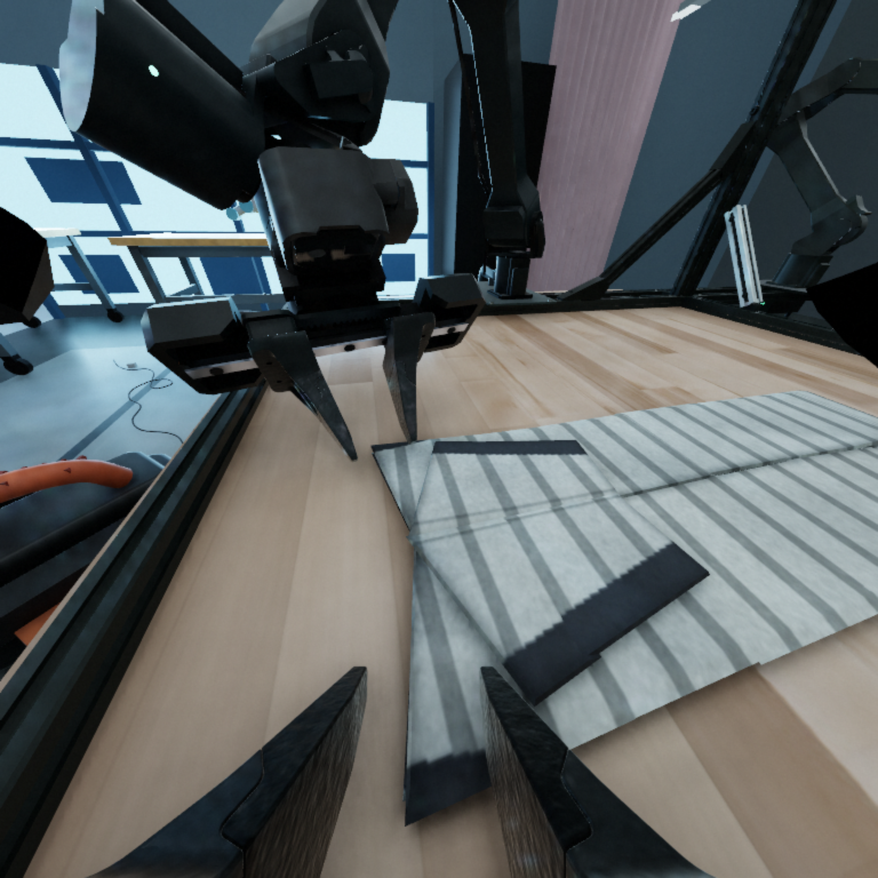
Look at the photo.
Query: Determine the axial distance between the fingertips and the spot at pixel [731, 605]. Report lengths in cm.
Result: 3
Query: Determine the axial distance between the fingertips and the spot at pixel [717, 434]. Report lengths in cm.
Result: 12
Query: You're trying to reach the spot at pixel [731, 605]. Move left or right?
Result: right
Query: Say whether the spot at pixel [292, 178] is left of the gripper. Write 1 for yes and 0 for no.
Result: 1
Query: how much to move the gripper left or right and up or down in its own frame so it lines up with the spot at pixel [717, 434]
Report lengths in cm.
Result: 21 to the right, 9 up
